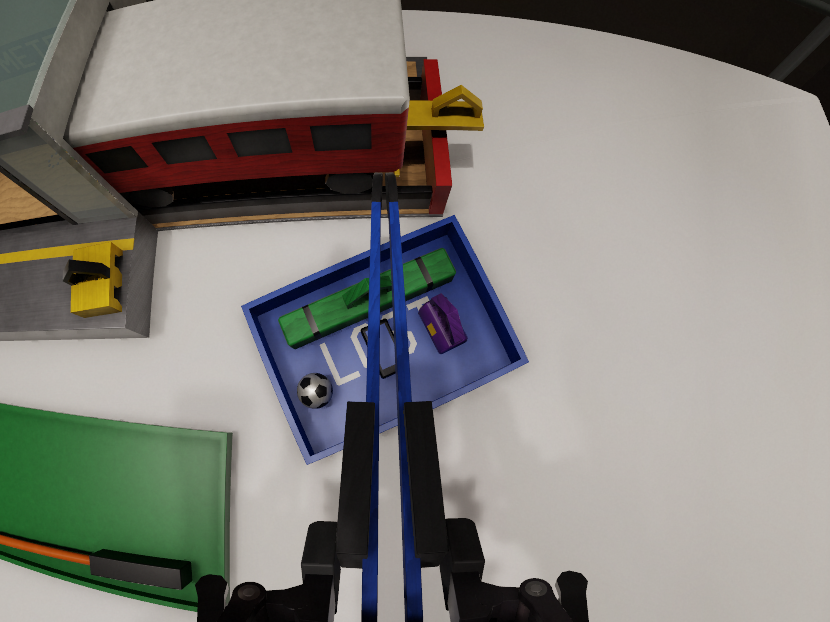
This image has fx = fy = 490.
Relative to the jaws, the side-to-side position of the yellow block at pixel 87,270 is 0.174 m to the left.
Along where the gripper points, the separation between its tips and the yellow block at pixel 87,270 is 0.149 m.
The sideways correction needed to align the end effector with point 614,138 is 0.191 m to the right.
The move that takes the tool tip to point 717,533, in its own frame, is 0.256 m to the right, 0.137 m down and 0.136 m forward.
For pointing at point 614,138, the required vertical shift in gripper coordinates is up.
